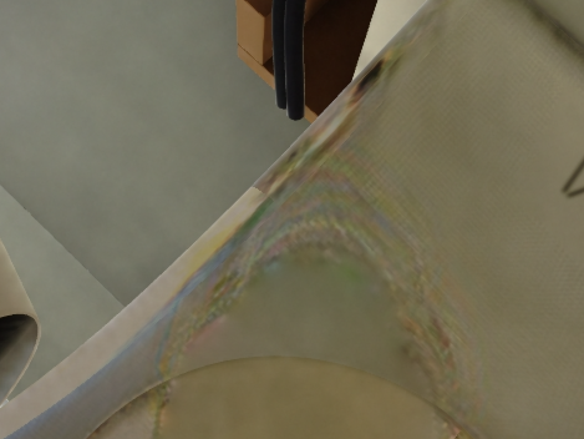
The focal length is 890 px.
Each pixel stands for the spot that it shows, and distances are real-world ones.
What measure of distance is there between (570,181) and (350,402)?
48 mm

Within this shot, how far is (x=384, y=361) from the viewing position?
0.429 ft

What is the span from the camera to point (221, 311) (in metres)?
0.131

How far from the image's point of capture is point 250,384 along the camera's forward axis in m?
0.128

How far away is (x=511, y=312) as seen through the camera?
13.3cm

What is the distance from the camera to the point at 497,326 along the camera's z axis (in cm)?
13.3

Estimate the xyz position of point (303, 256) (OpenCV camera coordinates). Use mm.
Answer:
(2, 6, 134)

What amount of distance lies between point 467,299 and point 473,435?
2.0 centimetres

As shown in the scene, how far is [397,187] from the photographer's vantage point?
136 millimetres

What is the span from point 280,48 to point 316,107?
6.8 centimetres

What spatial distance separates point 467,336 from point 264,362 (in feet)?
0.100

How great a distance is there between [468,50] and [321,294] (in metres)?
0.046

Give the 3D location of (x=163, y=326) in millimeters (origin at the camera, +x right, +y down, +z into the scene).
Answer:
(-19, 16, 131)

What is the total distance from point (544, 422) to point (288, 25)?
11.4 cm

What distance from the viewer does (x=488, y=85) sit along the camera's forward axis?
141 millimetres

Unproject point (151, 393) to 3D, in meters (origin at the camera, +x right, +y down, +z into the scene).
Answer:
(-0.021, 0.025, 0.128)

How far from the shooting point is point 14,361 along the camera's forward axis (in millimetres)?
194

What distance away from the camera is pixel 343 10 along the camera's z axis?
0.287 meters
